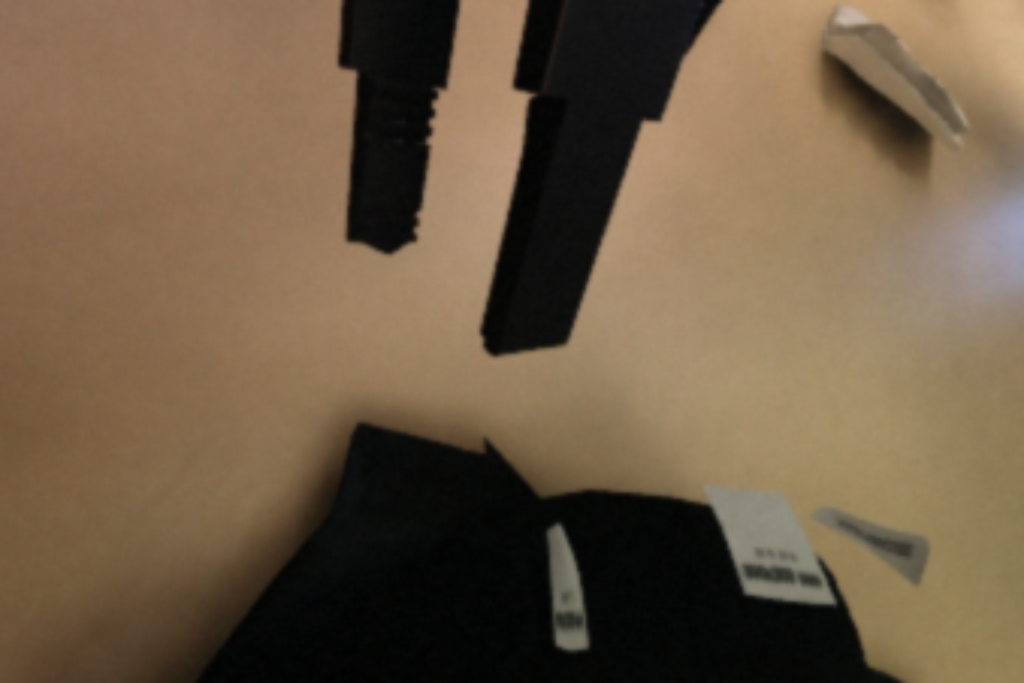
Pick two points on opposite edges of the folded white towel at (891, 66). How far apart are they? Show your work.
Actual size: about 17.4 cm
Edge pixels: (830, 17), (966, 126)
Size in the image = sqrt((966 - 830)^2 + (126 - 17)^2) = 174 px
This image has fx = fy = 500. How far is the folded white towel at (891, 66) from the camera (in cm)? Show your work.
Distance from the camera = focal length * actual size / size in the image = 500 * 17.4 / 174 = 50.0 cm
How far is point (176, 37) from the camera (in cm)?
27.8
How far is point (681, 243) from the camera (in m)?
0.349
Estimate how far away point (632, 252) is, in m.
0.330
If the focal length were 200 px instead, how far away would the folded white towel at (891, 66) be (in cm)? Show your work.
Distance from the camera = focal length * actual size / size in the image = 200 * 17.4 / 174 = 20.0 cm
